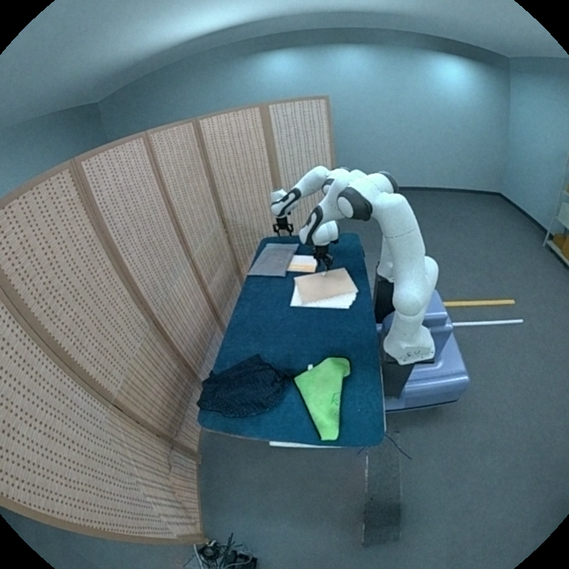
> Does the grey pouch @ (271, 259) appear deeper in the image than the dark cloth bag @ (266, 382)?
yes
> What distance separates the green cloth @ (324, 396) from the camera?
~0.841 m
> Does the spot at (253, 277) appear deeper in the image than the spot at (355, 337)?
yes
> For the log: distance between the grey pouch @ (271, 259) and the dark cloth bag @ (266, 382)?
~0.830 m
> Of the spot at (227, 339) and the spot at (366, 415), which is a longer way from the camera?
the spot at (227, 339)
